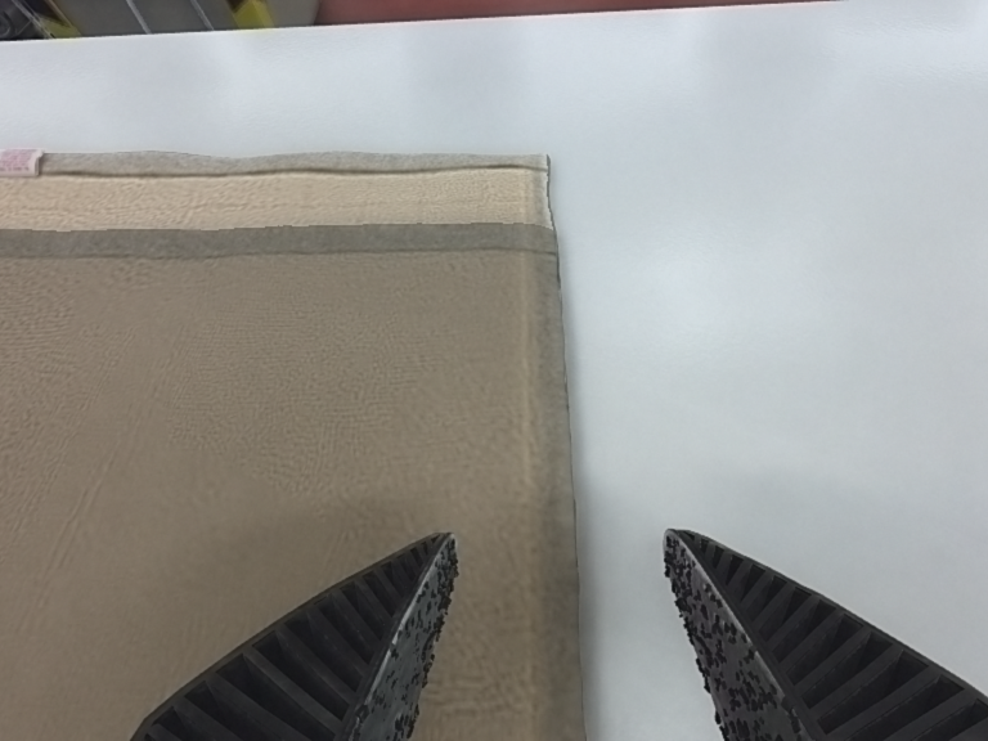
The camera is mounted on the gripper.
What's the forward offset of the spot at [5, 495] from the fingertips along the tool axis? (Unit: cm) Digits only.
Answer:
3.3
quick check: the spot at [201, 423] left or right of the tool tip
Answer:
left
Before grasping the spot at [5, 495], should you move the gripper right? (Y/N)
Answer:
N.
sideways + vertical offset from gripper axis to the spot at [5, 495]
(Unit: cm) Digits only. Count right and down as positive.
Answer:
-17.7, 1.6
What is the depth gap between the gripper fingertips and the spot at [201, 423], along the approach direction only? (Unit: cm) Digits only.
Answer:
5.2
